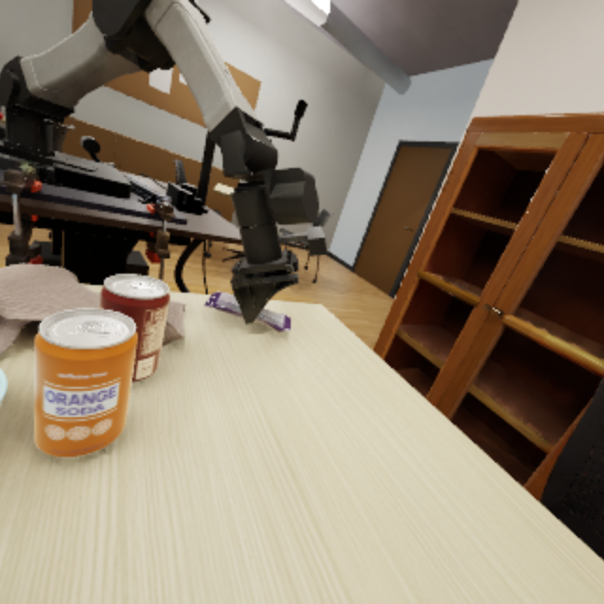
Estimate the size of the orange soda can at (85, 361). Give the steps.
Physical size: about 11.2 cm
Opposite edges: (85, 308), (85, 454)
Apparent size = 454 - 308 = 146 px
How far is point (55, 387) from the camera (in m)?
0.19
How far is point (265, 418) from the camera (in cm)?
32.6
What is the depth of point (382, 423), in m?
0.39
